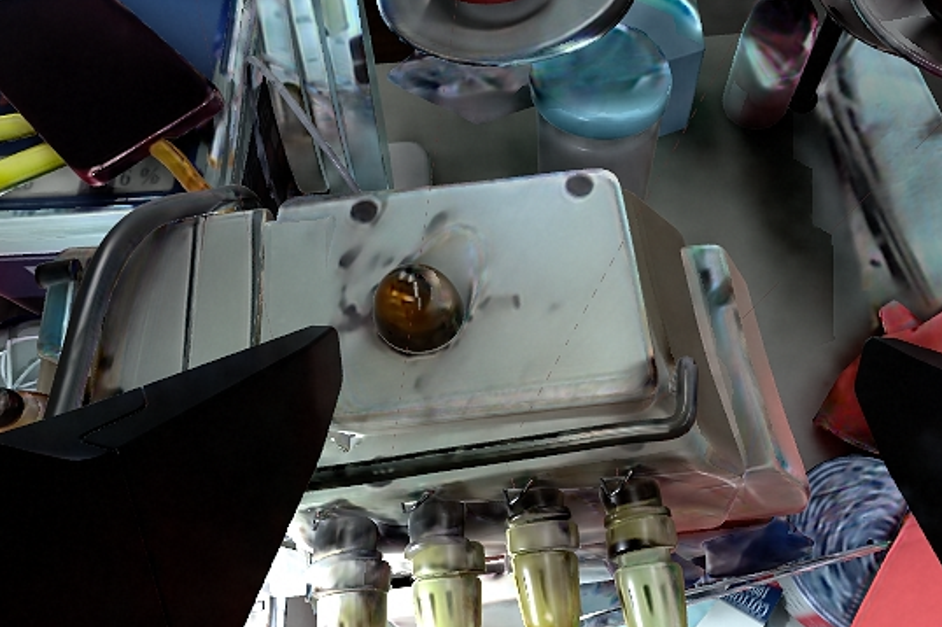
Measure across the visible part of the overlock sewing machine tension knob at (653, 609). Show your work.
Physical span ≈ 1.8 cm
Edges: (623, 614), (686, 604)
Span in pixels = √((686 - 623)² + (614 - 604)²) = 64 px
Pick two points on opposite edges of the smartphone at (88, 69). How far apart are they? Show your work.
Physical span ≈ 8.0 cm
Edges: (29, 125), (141, 21)
Span in pixels = √((141 - 29)² + (125 - 21)²) = 153 px
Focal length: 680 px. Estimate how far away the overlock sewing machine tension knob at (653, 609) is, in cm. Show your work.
Distance from the camera = focal length · physical span / span in pixels = 680 · 1.8 / 64 = 19.1 cm
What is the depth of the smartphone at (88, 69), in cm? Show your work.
Distance from the camera = focal length · physical span / span in pixels = 680 · 8.0 / 153 = 35.6 cm
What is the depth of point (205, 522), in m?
0.075
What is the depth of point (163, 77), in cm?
34.1
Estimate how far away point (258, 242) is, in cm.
21.7
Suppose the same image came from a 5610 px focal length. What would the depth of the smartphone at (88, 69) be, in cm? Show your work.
Distance from the camera = focal length · physical span / span in pixels = 5610 · 8.0 / 153 = 293.3 cm
